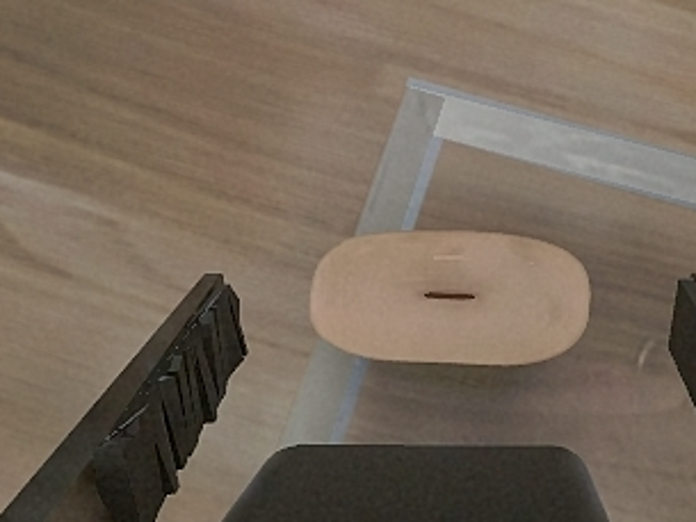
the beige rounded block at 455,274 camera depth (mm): 133
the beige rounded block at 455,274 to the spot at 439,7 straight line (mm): 134
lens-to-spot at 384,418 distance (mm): 216
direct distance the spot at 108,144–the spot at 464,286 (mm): 165
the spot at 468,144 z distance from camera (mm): 215
